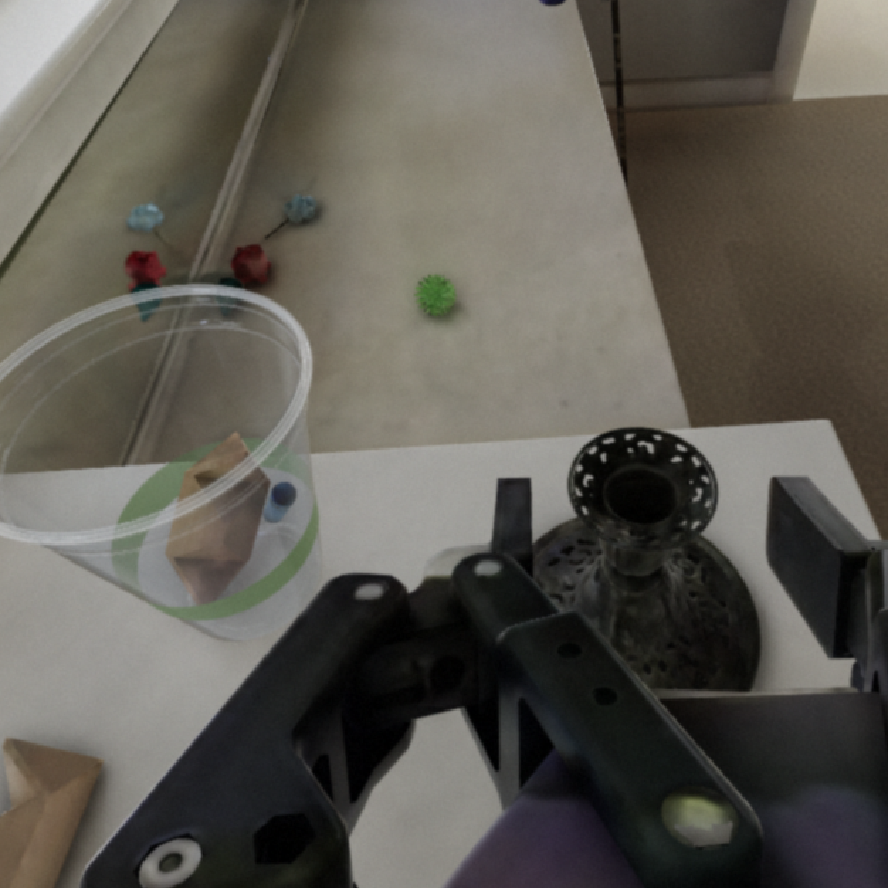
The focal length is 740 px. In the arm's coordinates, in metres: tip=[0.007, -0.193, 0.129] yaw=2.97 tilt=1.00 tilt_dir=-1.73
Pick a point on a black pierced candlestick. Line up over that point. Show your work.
Black pierced candlestick: at (653, 597)
Spot straight below the gripper: (615, 699)
Error right in the picture ≈ 0.012 m
Error up in the picture ≈ 0.018 m
Picture right, in the arm's axes = (cos(yaw), sin(yaw)) = (cos(2.97), sin(2.97)) = (-0.985, 0.171)
Picture up, in the arm's axes = (-sin(yaw), cos(yaw)) = (-0.171, -0.985)
Move = error right × picture right + error up × picture up = 0.012 × (-0.985, 0.171) + 0.018 × (-0.171, -0.985) = (-0.015, -0.016) m
Target = tip + move = (0.007, -0.193) + (-0.015, -0.016) = (-0.008, -0.209) m
Distance to move = √((-0.015)² + (-0.016)²) = 0.022 m
Lined up before moving (within 0.02 m)? 0.022 ≥ 0.02, so no
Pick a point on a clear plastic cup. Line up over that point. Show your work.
Clear plastic cup: at (104, 419)
Spot straight below the gripper: (615, 699)
Error right in the picture ≈ -0.168 m
Error up in the picture ≈ 0.071 m
Picture right, in the arm's axes = (cos(yaw), sin(yaw)) = (cos(2.97), sin(2.97)) = (-0.985, 0.171)
Picture up, in the arm's axes = (-sin(yaw), cos(yaw)) = (-0.171, -0.985)
Move = error right × picture right + error up × picture up = -0.168 × (-0.985, 0.171) + 0.071 × (-0.171, -0.985) = (0.153, -0.099) m
Target = tip + move = (0.007, -0.193) + (0.153, -0.099) = (0.160, -0.292) m
Distance to move = √(0.153² + (-0.099)²) = 0.182 m
Lined up before moving (within 0.02 m)? 0.182 ≥ 0.02, so no
